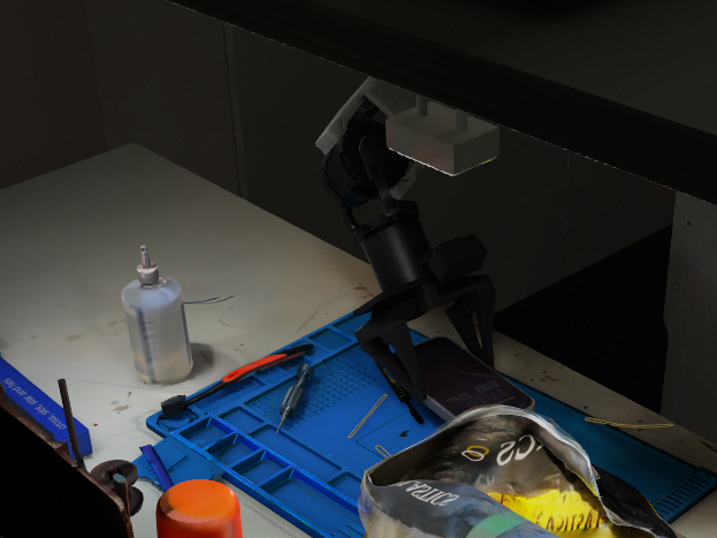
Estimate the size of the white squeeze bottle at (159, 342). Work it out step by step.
True size ~ 10.3 cm
Opposite edges: (149, 283), (166, 383)
Size in the image = sqrt((166 - 149)**2 + (383 - 283)**2) = 101 px
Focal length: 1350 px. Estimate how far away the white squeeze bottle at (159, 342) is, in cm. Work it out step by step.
Distance from the camera = focal length * true size / size in the image = 1350 * 10.3 / 101 = 137.7 cm
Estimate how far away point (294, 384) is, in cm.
133.5
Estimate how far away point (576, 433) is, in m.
1.238
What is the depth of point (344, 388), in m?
1.323
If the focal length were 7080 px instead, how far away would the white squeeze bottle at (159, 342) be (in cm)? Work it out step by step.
Distance from the camera = focal length * true size / size in the image = 7080 * 10.3 / 101 = 722.0 cm
